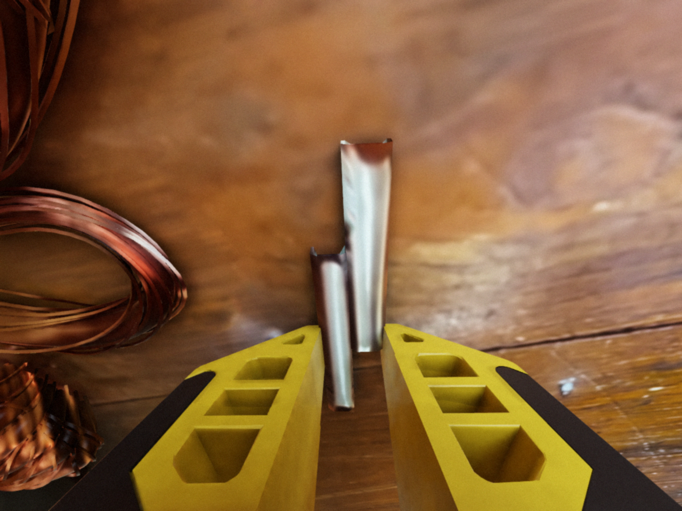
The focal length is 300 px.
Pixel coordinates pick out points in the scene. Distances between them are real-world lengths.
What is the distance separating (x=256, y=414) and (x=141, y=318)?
0.136 feet

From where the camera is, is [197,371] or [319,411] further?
[319,411]

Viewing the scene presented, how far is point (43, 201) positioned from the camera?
0.063 meters

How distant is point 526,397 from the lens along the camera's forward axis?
53 mm

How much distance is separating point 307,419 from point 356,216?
0.152 feet

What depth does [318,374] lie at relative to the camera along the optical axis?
3.31 inches

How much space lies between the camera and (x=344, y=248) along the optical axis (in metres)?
0.078

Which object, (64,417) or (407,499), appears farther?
(64,417)

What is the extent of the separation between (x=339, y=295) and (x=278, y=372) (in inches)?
0.96

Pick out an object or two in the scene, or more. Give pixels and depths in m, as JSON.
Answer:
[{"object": "short silvery tubes", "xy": [326, 267], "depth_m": 0.075}, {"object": "copper wire coil", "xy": [115, 233], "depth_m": 0.067}, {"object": "thin metal strip", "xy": [372, 252], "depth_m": 0.073}]

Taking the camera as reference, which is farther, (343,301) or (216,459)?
(343,301)

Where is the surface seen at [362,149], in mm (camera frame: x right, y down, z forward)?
(4, -21, 60)

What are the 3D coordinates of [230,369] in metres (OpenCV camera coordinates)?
(-0.024, 0.025, 0.066)

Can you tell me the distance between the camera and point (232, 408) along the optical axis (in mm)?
62

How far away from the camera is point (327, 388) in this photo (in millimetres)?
102

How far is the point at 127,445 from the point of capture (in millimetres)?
45

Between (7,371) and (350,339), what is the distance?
4.30 inches

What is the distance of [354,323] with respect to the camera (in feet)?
0.280
